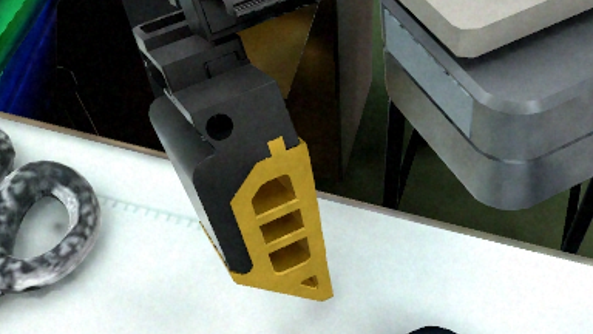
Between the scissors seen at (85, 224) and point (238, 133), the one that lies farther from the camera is the scissors seen at (85, 224).
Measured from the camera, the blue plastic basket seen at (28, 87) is 0.762 meters away.
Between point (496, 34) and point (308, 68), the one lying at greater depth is point (308, 68).
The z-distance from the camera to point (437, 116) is 0.122 meters.
